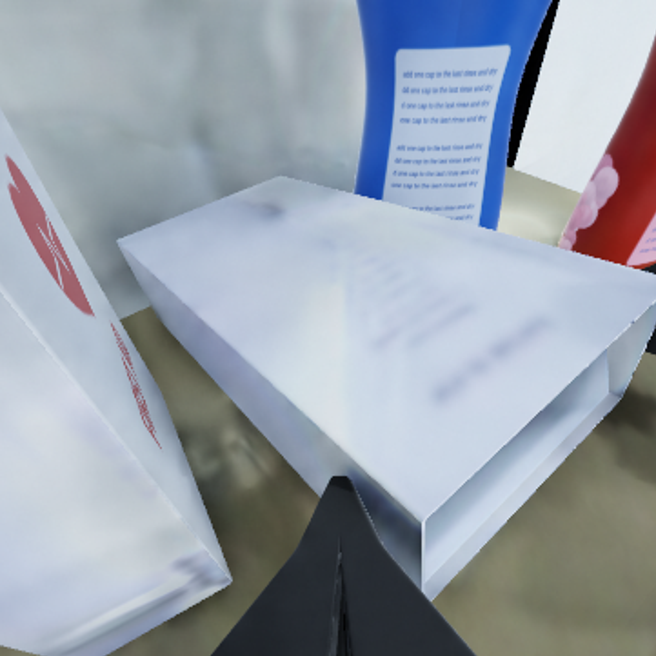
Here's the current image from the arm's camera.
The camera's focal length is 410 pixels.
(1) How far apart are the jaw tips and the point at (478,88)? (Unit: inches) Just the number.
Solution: 7.9
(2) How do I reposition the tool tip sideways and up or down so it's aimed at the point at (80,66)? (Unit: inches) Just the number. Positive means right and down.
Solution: (-5.4, -4.7)
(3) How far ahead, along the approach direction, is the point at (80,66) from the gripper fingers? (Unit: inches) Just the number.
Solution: 7.4
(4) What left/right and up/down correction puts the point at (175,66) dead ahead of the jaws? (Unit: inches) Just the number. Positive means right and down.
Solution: (-3.8, -4.9)
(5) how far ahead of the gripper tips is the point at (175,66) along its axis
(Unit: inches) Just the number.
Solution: 8.6
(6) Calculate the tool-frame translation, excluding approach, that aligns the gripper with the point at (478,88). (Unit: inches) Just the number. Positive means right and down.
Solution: (2.7, -4.2)
